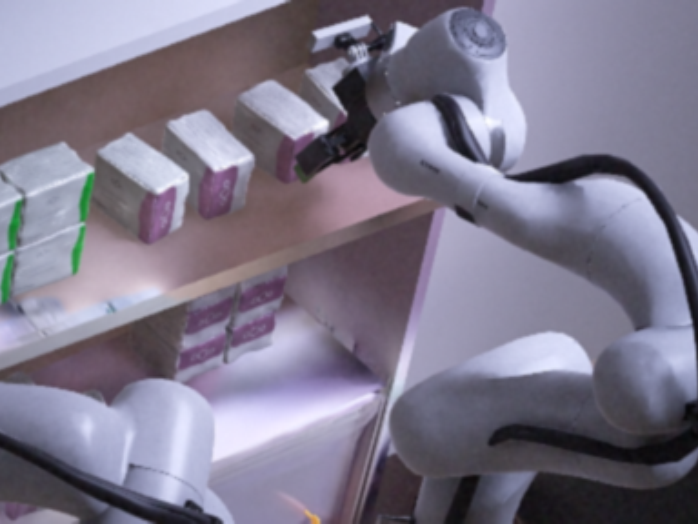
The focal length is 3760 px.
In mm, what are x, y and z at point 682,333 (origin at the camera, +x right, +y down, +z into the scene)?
(340, 73, 3830)

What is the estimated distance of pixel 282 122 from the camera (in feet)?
14.198

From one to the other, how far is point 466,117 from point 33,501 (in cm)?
81.8

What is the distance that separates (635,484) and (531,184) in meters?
0.331

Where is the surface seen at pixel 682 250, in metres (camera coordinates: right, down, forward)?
(0.334, -0.012, 3.760)

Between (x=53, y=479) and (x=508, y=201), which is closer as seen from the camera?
(x=53, y=479)

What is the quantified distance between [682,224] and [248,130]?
68.6 cm

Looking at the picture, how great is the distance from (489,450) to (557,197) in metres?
0.302

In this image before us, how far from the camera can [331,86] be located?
4.398m

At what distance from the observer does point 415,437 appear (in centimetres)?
404.7

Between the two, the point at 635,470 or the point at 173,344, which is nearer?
the point at 635,470

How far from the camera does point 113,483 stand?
3.365 meters

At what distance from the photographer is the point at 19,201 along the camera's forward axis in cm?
402.7

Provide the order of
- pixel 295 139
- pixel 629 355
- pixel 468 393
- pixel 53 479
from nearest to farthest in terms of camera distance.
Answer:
pixel 53 479 → pixel 629 355 → pixel 468 393 → pixel 295 139

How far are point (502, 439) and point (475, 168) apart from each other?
11.57 inches

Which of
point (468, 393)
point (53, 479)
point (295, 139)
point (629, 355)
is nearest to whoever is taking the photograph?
point (53, 479)

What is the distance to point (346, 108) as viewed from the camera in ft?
13.841

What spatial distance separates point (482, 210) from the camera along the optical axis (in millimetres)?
3941

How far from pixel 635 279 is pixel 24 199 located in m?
0.676

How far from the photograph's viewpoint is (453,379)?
13.347 ft

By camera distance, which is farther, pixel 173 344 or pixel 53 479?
pixel 173 344

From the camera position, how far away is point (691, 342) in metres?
3.822

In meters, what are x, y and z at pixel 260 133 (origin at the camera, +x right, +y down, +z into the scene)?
(-0.102, -0.148, 4.347)
